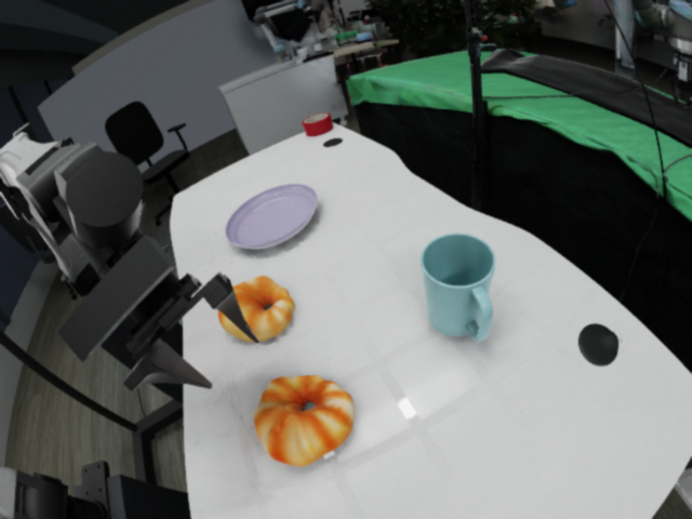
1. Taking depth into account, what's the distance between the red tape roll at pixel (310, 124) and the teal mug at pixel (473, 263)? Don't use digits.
Seventy-five centimetres.
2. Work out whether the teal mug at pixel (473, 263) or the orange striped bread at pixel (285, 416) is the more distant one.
The teal mug.
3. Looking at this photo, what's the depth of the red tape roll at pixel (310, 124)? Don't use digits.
Eighty-eight centimetres.
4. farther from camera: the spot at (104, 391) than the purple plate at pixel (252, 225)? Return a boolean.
True
